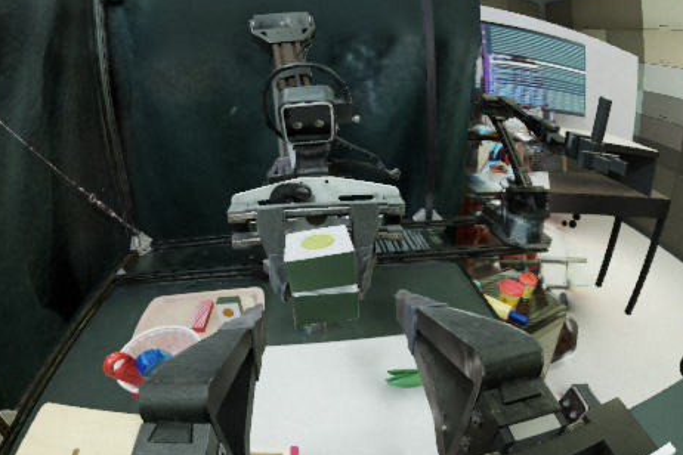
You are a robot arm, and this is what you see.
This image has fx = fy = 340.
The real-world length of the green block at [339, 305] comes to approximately 3.7 centimeters.
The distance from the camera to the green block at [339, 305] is 19.0 centimeters.
